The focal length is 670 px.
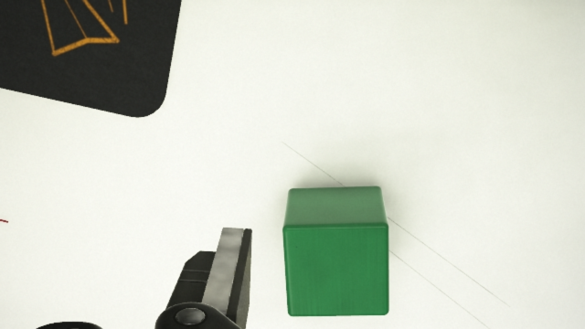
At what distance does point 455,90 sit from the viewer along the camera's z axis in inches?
12.97

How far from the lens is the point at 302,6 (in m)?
0.319

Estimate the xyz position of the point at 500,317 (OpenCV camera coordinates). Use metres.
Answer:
(0.117, 0.086, 0.373)

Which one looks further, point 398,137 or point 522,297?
point 522,297

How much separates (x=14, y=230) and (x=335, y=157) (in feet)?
0.601

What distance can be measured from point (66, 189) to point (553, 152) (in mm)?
256

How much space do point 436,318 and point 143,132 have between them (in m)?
0.192

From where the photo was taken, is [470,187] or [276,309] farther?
[276,309]

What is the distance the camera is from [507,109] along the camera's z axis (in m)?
0.331

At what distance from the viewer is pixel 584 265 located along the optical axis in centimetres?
35.9

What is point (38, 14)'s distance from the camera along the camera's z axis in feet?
1.067

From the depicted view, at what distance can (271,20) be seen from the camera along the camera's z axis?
322 mm

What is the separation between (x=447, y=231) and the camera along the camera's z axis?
35.6 cm

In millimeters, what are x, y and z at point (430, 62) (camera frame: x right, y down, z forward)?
(67, -50, 325)

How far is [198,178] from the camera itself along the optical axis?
353 mm

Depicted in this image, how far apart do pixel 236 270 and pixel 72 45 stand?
0.233 m
